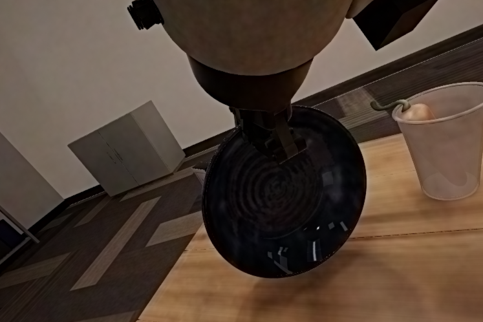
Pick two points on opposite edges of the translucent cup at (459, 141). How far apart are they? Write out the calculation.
True size ≈ 14.4 cm
Opposite edges: (437, 87), (478, 187)
Size in the image = sqrt((478 - 437)^2 + (187 - 87)^2) = 108 px
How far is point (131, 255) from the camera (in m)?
1.776
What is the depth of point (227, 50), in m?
0.097
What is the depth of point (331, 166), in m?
0.343
